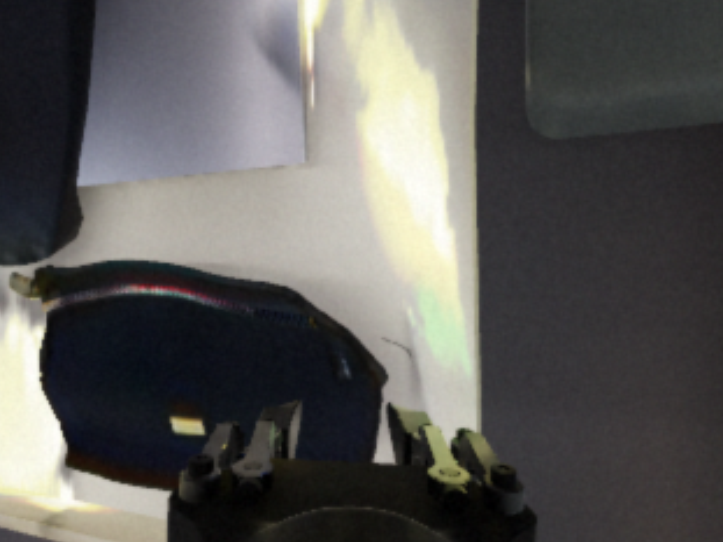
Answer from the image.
Hey, is the spot at pixel (15, 1) within 80 centimetres of your fingertips right now?
yes
